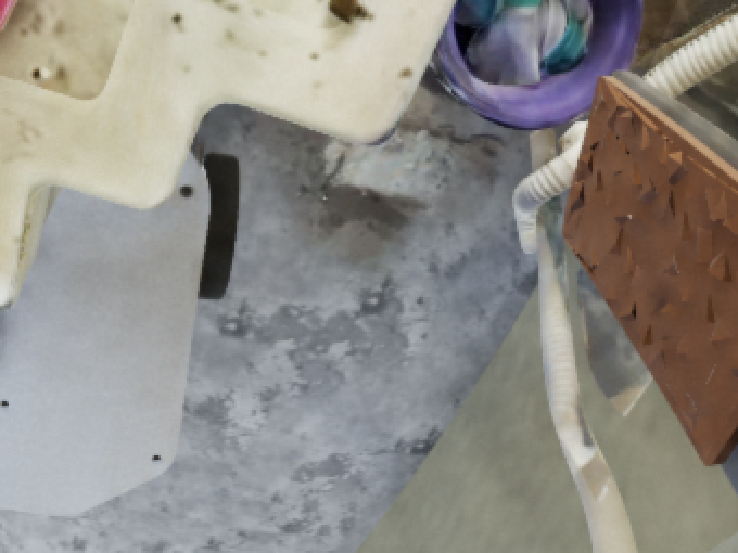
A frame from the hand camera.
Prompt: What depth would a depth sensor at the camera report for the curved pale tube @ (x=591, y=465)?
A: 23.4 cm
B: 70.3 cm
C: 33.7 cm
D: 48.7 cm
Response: B

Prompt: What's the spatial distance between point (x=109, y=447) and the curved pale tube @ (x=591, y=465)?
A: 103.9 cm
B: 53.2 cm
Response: B

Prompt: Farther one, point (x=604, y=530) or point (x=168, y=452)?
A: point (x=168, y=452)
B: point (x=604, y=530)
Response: A

